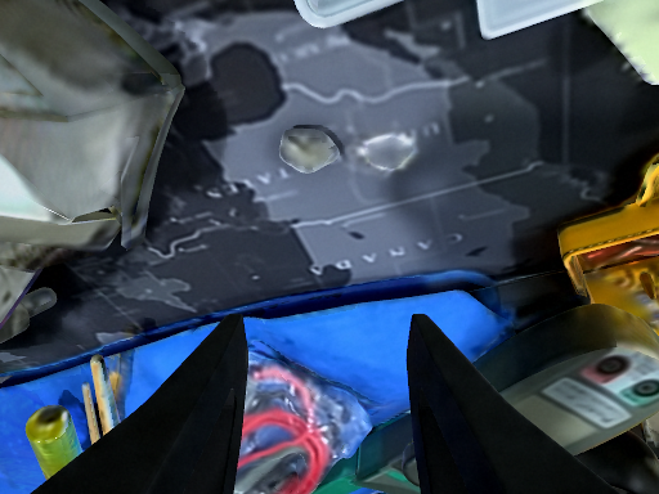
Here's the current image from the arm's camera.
[request] the depth at pixel x=228, y=486? Give it in cm. Round it. Just the number.
[reply] 9
[request] Tell me how far into the scene the thin brush at x=92, y=425 sits, measured from the camera. Give it in cm. Round it. Just the number.
[reply] 23
[request] Find the depth of the wooden brush at x=103, y=404. Give it in cm. Round it. Just the number.
[reply] 21
[request] Camera distance of pixel x=79, y=66? Give it in cm. Round it. Just the number.
[reply] 11
[request] How far off is pixel x=134, y=161 from whoever took this picture? Give it in cm. Round it. Just the number.
[reply] 12
